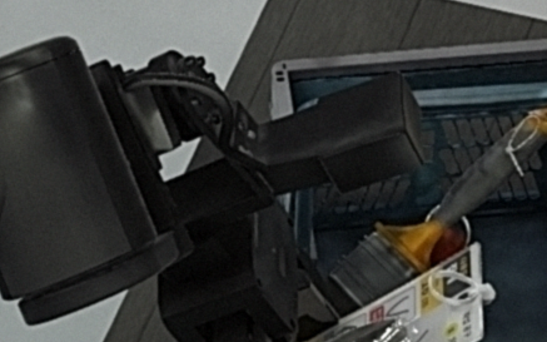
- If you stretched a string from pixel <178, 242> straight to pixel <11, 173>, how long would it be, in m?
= 0.11
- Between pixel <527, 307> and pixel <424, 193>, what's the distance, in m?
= 0.10
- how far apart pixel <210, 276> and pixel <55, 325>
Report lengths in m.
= 1.55
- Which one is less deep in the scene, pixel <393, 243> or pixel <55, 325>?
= pixel <393, 243>
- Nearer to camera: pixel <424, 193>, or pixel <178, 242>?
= pixel <178, 242>
